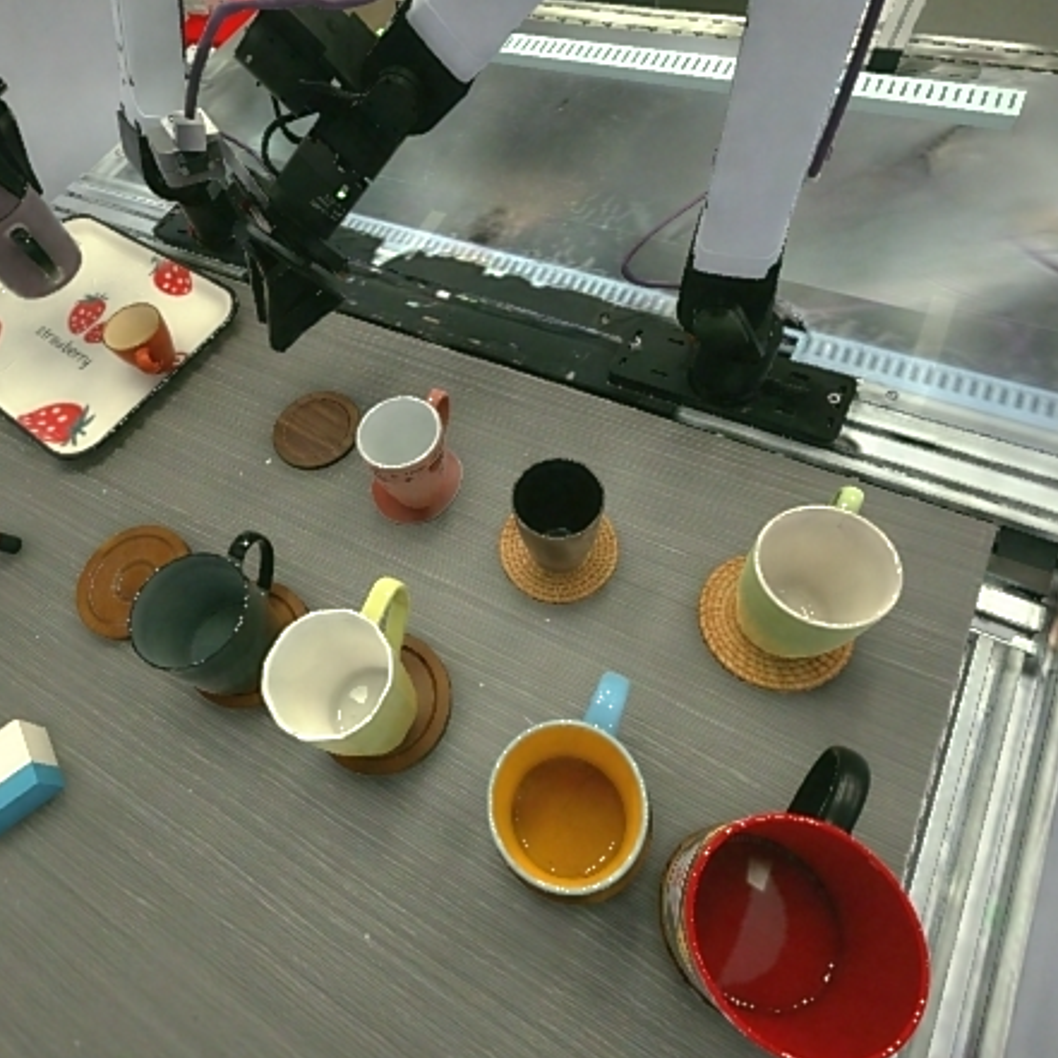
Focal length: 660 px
### Would the blue cup near (543, 807) make it through a 1 inch-wide passage? (Y/N)
N

### What depth would a depth sensor at the camera report for the blue cup near (543, 807)?
~17.8 inches

### Is the width of the pale green cup near (365, 711) above 8 inches? (Y/N)
N

### The blue cup near (543, 807) to the pale green cup near (365, 711), how far?
~5.7 inches

### For this image, determine the depth of the pale green cup near (365, 711).
~19.7 inches

